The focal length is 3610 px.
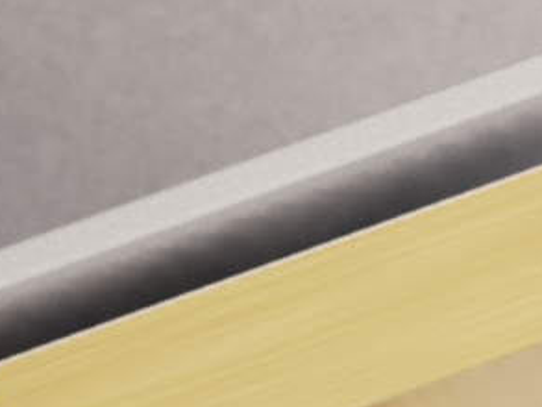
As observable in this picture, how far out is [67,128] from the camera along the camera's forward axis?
4544 millimetres

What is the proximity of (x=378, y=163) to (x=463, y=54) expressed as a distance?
44.33 inches

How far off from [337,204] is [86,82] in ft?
3.693

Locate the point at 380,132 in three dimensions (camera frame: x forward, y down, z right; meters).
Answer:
(3.406, -0.067, 0.103)

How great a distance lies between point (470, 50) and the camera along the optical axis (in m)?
4.538

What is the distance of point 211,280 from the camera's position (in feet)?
11.673

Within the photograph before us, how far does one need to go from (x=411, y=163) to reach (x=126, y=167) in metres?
1.105

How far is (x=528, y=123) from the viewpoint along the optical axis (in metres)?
3.470

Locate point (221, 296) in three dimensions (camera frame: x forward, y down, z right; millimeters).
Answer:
(3328, 86, -46)

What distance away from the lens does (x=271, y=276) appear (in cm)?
333.1

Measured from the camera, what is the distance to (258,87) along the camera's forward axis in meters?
4.543

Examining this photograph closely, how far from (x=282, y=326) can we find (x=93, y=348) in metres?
0.175

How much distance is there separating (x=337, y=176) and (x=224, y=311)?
0.632 ft

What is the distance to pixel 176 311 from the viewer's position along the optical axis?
332.6cm

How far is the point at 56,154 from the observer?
4.532 metres

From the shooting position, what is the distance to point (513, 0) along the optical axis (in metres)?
4.558

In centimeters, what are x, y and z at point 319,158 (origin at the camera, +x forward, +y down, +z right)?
(340.1, -4.3, 4.5)
